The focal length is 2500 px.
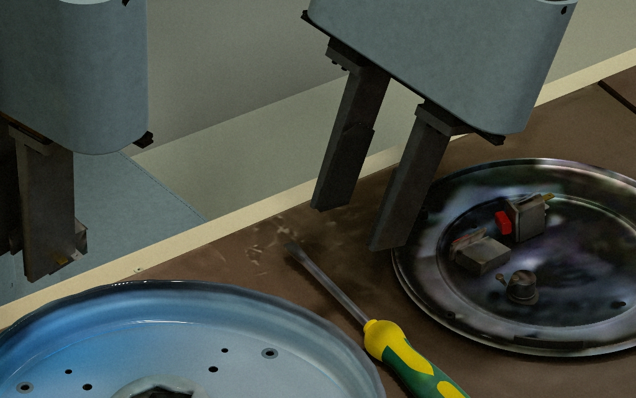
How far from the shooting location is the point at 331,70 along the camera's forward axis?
2839mm

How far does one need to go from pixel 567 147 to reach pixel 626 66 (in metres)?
0.117

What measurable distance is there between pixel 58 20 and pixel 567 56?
1812 mm

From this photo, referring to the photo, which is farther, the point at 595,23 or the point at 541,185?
the point at 595,23

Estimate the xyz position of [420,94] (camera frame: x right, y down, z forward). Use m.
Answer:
(0.058, -0.059, 1.413)

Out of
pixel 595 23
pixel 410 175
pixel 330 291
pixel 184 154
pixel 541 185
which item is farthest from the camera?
pixel 595 23

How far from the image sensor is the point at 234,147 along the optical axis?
2.713 meters

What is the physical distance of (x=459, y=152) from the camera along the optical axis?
66.77 inches

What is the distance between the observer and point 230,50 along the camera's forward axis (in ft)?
9.419

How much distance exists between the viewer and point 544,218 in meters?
1.617

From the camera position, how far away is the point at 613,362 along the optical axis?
1.532 m

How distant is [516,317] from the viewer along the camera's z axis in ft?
5.106

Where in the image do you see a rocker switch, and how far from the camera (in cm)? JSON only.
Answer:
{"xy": [466, 253], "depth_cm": 158.7}

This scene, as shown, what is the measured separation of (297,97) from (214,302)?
1334 mm

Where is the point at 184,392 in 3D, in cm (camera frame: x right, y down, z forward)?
(-7.6, 11.0, 142.7)

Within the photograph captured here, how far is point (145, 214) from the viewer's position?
201.4 cm

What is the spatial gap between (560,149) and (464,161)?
2.68 inches

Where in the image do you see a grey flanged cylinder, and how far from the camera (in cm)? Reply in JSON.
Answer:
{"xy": [522, 293], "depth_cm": 156.1}

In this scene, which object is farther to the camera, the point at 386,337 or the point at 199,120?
the point at 199,120
